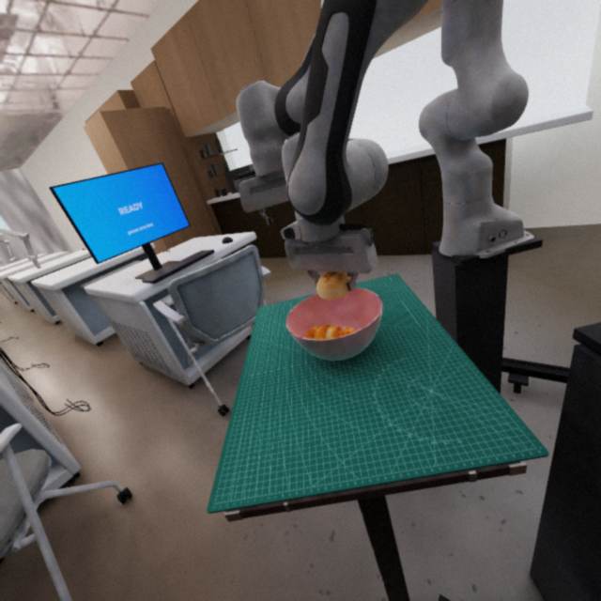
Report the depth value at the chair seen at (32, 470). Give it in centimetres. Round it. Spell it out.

One hundred centimetres

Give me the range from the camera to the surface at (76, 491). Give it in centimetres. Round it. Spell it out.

One hundred ten centimetres

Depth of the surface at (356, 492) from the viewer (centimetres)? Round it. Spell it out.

Thirty-seven centimetres

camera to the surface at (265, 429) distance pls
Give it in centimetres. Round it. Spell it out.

Fifty centimetres

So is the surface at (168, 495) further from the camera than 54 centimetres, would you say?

Yes

